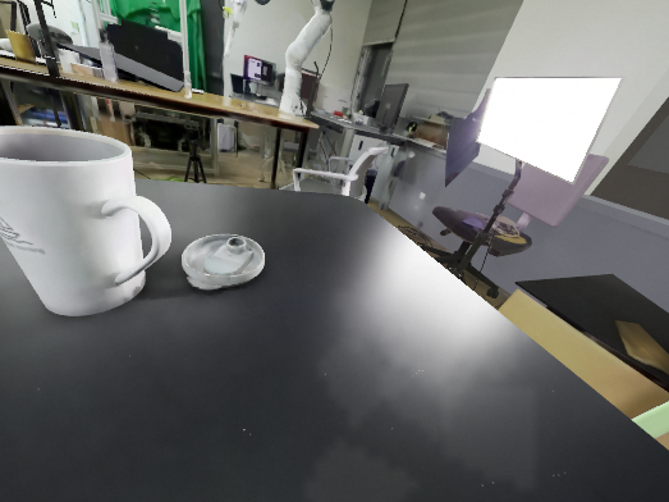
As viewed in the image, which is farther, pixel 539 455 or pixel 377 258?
pixel 377 258

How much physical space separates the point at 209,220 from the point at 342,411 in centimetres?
31.3

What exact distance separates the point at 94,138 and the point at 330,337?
10.23 inches

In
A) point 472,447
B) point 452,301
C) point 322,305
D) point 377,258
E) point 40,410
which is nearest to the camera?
point 40,410

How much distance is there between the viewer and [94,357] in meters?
0.165

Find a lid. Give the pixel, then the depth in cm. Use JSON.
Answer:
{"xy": [221, 252], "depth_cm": 28.7}

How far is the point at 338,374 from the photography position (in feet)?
0.671

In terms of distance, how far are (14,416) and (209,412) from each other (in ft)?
0.341

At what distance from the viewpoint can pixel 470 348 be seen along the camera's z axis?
270mm

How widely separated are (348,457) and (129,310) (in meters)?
0.208

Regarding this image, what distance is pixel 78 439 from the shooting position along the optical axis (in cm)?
12.8

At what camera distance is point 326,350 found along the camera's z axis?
22.2cm

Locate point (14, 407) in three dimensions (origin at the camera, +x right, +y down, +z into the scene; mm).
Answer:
(-187, 92, 131)

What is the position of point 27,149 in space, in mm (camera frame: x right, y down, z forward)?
(-226, -74, 167)

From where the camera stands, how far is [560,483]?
18.0cm

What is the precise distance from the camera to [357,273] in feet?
1.116

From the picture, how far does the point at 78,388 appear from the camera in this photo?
147 mm

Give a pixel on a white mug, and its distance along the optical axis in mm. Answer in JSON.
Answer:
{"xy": [60, 243], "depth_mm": 152}

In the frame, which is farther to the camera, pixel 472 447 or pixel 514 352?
pixel 514 352
